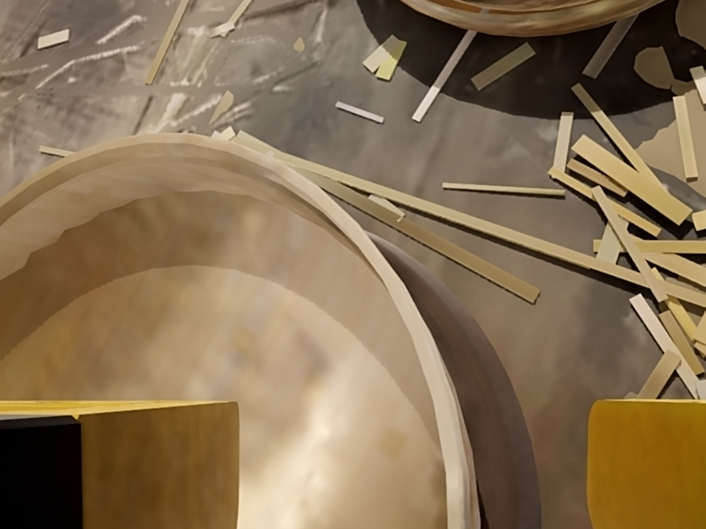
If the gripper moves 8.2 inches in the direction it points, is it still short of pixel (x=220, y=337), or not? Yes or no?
No

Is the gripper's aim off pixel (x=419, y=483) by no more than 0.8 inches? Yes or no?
No

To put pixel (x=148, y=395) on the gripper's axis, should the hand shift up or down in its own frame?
Down

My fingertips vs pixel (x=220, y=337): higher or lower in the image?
Lower

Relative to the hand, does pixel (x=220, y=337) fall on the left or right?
Left

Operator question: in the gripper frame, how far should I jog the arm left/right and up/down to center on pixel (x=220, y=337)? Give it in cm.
Left 3.2 centimeters; down 2.0 centimeters

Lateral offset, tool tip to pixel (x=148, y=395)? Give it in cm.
Left 5.1 centimeters

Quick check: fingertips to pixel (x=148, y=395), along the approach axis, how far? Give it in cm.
10.7 centimeters

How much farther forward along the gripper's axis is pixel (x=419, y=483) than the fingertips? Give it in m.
0.070 meters

